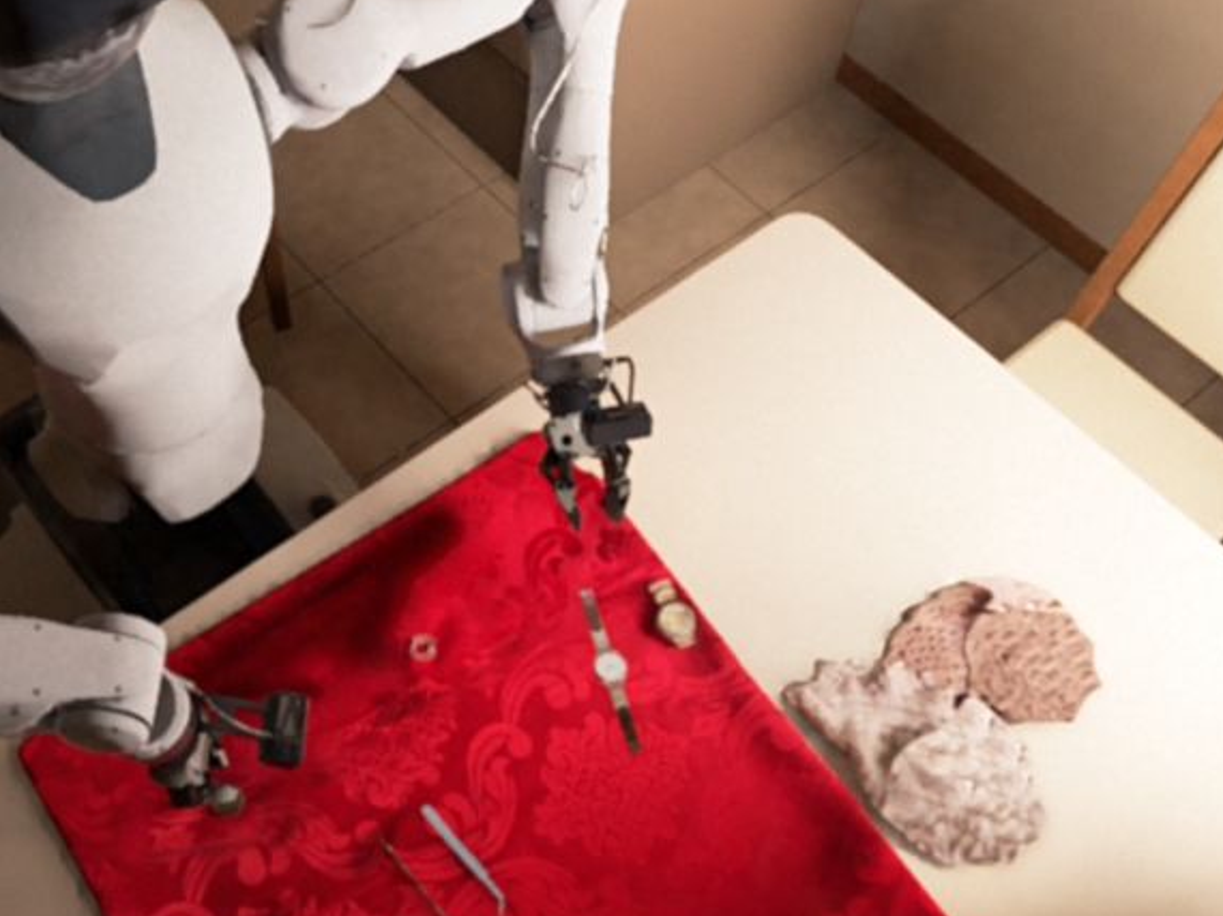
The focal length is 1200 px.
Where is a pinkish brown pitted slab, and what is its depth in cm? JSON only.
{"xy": [994, 655], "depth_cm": 136.0}
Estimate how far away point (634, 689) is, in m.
1.359
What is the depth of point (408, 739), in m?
1.321
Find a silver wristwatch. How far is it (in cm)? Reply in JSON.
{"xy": [603, 661], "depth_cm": 135.9}
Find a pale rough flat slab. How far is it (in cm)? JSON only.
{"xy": [994, 811], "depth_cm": 129.1}
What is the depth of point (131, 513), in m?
1.863
